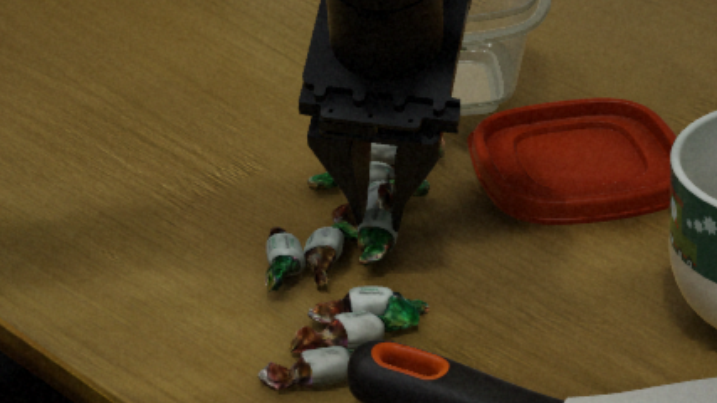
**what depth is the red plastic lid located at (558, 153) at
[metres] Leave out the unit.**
1.43

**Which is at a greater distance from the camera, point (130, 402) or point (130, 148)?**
point (130, 148)

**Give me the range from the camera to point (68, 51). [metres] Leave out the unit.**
1.56

